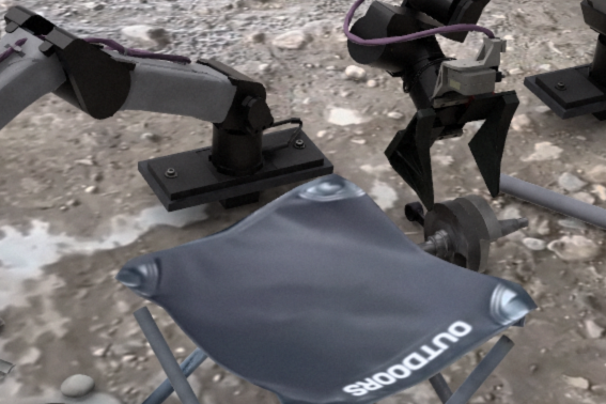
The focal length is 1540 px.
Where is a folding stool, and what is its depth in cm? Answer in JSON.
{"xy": [289, 283], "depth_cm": 150.8}
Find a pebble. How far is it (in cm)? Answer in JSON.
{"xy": [73, 385], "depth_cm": 163.8}
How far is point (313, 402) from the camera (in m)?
1.351
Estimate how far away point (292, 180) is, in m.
1.924
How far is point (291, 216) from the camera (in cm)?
157.1
